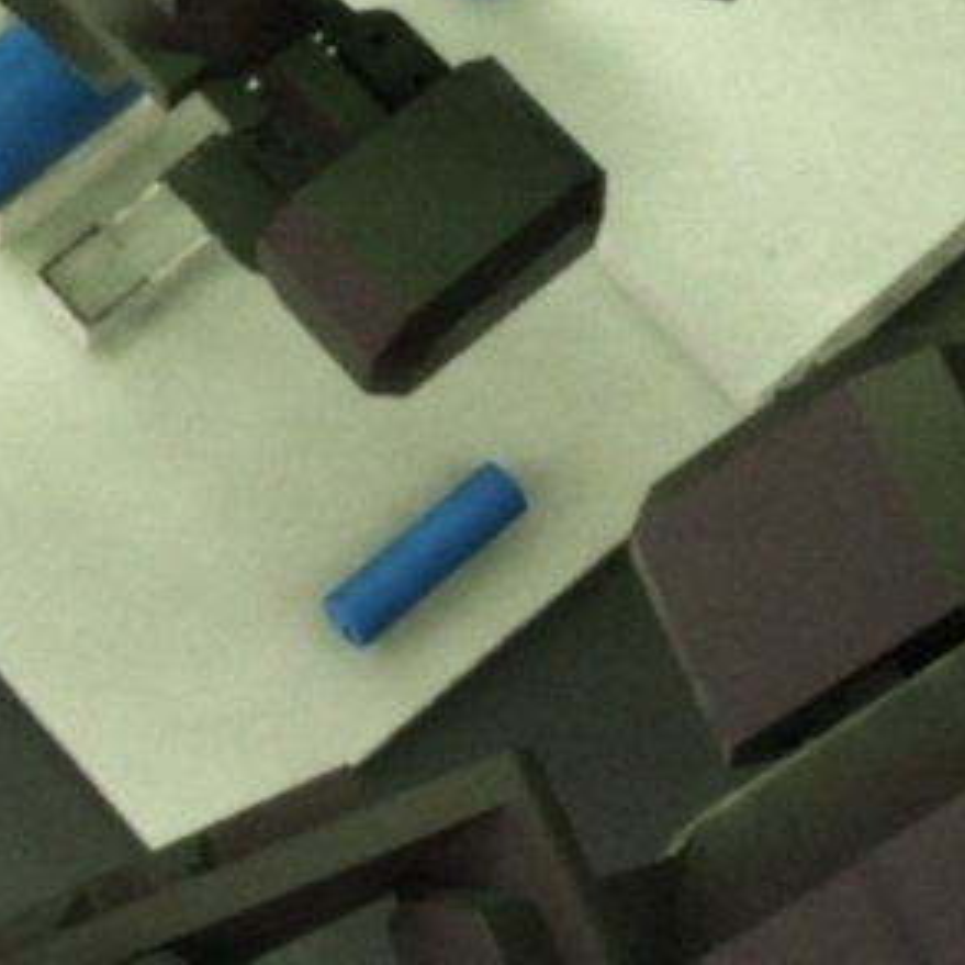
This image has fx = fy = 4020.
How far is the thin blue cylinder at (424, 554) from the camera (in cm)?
89.7
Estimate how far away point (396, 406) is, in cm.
90.7
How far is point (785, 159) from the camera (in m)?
0.918
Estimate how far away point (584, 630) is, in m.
0.891
